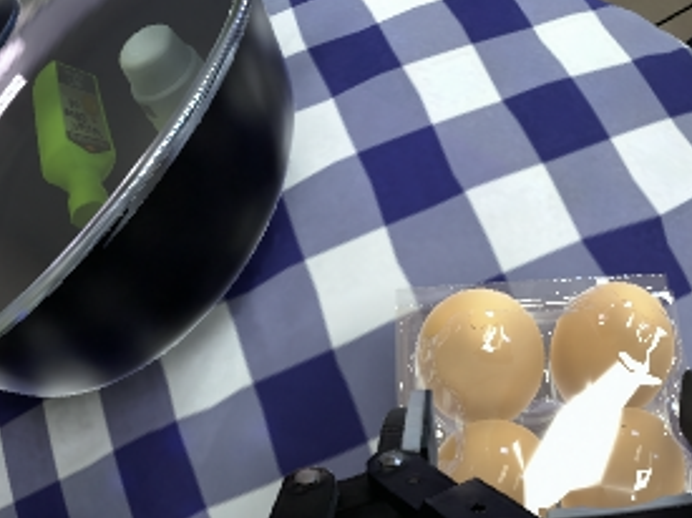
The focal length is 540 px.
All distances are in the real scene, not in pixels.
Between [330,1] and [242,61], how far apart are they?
0.542ft

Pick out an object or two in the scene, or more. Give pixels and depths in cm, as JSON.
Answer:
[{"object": "egg", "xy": [484, 300], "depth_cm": 16.2}, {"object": "glass pot lid", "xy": [26, 144], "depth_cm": 15.2}]

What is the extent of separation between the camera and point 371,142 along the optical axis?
0.268 metres

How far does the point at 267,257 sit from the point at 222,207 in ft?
0.200

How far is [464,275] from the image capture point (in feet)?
0.757

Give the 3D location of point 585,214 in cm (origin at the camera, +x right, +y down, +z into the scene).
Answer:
(10.8, -2.3, 23.0)

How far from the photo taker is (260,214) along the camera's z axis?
22.6cm

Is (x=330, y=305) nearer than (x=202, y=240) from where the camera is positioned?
No

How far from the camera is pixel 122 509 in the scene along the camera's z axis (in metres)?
0.225

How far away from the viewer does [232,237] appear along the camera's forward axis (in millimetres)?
213

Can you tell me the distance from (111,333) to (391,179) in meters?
0.143

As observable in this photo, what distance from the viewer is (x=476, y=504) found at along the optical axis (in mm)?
84

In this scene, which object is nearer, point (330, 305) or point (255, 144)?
point (255, 144)

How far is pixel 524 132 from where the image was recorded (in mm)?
252

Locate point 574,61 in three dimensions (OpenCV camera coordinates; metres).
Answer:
(0.119, -0.113, 0.264)

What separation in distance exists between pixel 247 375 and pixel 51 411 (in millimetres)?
120

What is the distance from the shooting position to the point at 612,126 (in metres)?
0.244
